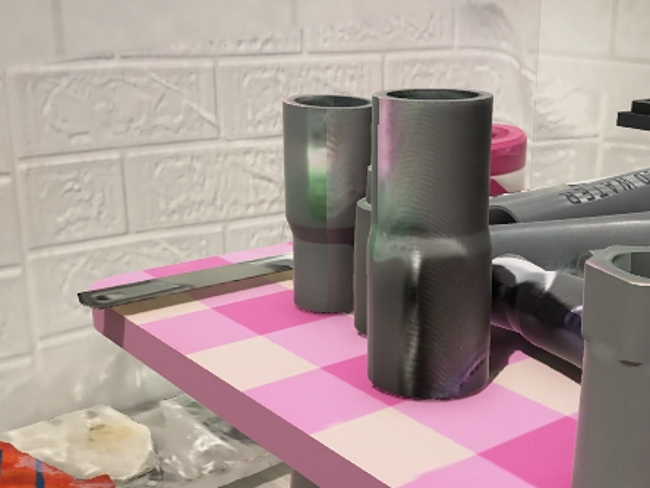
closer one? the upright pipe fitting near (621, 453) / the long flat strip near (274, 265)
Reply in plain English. The nearer one is the upright pipe fitting.
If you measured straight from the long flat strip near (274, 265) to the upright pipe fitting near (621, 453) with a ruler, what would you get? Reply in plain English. Best guess: 22.1 cm.
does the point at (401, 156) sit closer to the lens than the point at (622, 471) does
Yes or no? no
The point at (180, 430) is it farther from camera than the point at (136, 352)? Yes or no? yes
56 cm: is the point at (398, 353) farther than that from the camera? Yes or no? no
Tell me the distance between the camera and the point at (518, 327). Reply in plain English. Depth: 32.2 cm.
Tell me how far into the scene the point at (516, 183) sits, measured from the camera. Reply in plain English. 100.3 cm, roughly.
